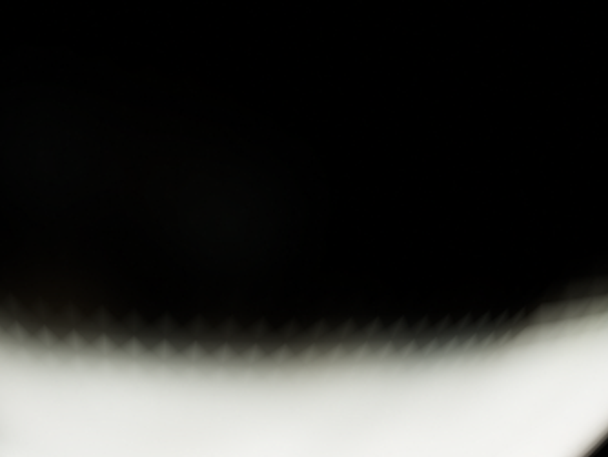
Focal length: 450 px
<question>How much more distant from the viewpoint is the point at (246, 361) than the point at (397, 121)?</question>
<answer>Around 82 mm, I think.</answer>
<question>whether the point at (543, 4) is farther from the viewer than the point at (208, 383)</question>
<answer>No.</answer>
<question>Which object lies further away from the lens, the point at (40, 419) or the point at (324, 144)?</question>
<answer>The point at (40, 419) is more distant.</answer>
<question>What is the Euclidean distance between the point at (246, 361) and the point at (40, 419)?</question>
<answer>Close to 194 mm.</answer>
